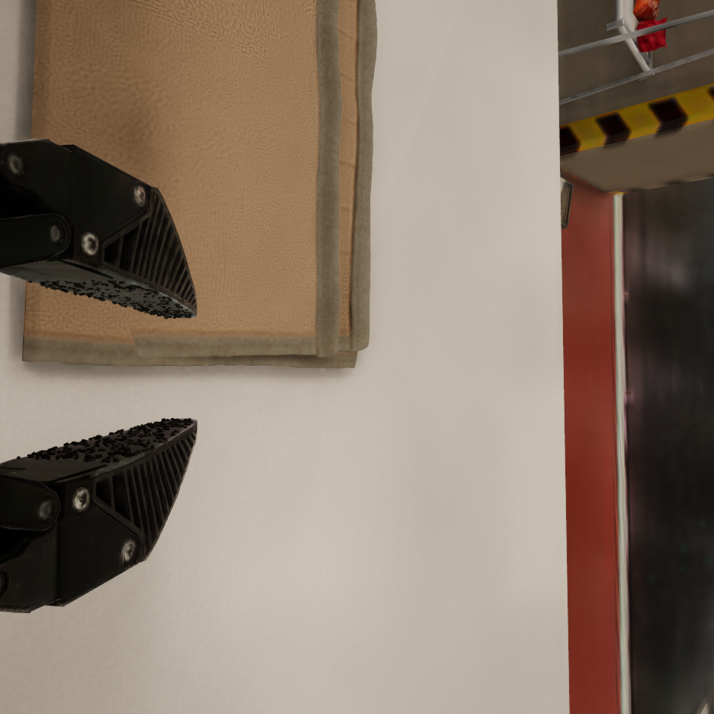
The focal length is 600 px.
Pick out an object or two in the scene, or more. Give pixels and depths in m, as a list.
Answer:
- rack [621, 16]: 1.693 m

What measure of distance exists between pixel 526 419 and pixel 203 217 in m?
0.40

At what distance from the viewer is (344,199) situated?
392 mm

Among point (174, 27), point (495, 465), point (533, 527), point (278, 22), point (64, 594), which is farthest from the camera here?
point (533, 527)

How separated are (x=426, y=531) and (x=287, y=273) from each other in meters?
0.25

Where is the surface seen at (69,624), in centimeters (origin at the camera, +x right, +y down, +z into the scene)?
(-13.2, 12.3, 29.2)

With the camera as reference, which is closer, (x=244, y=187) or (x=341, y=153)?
(x=244, y=187)

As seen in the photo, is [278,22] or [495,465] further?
[495,465]

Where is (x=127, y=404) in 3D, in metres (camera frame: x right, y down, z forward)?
(-0.114, 0.023, 0.309)

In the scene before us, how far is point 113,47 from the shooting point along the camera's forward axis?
28.8 cm

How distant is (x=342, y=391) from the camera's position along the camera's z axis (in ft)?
1.36

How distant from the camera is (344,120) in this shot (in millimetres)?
388

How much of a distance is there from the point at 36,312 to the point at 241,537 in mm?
168

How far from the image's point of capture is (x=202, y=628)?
0.34m

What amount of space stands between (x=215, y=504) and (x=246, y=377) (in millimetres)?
73

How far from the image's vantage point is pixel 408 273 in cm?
46.5

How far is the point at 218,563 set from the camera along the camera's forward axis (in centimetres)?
34.7

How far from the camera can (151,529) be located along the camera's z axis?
6.47 inches
